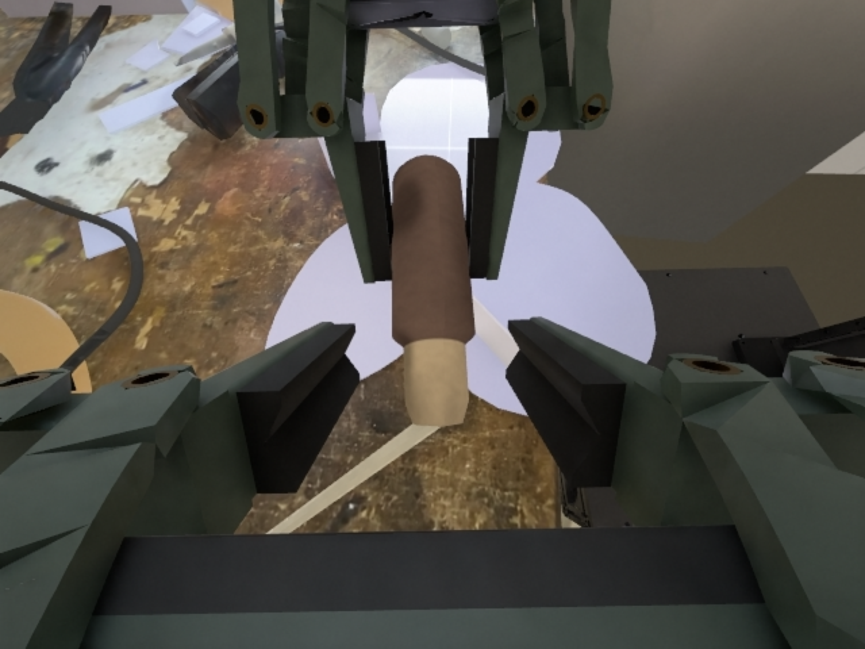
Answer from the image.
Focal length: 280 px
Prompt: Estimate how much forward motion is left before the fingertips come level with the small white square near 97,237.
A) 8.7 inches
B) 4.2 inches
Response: A)

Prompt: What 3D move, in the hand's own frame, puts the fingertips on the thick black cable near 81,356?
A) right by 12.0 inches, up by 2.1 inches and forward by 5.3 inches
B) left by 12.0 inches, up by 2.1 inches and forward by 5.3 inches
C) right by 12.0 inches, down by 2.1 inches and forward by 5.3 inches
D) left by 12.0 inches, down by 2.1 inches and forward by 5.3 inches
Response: D)

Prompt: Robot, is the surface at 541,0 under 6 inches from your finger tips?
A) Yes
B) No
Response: A)

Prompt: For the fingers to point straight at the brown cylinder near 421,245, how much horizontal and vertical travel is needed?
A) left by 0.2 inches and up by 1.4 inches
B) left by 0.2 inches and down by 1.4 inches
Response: A)

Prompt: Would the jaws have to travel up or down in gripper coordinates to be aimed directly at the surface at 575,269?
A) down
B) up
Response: B)

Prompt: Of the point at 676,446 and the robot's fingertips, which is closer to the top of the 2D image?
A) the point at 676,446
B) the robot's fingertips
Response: B)

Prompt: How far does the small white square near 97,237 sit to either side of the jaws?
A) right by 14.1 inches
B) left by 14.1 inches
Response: B)

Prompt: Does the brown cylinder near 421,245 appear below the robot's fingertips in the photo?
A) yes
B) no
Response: B)

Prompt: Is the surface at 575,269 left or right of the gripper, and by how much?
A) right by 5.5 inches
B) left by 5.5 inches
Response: A)

